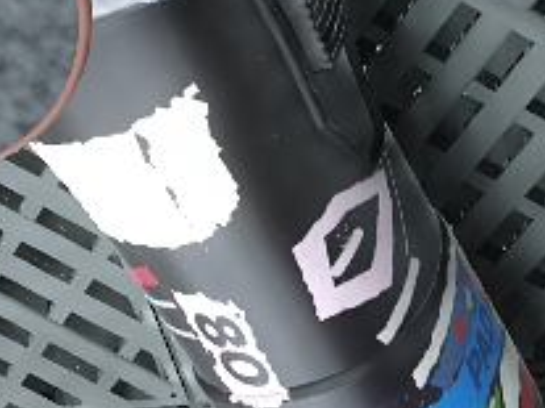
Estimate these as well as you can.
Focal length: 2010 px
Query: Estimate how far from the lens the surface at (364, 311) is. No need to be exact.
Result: 0.40 metres
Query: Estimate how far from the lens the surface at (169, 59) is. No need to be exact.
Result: 0.36 metres
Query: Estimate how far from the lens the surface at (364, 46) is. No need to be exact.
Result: 0.44 metres
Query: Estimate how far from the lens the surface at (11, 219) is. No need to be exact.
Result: 0.48 metres
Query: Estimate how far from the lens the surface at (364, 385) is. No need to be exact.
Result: 0.41 metres
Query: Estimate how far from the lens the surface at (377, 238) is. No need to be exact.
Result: 0.40 metres
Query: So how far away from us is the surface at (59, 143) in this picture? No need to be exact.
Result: 0.38 metres
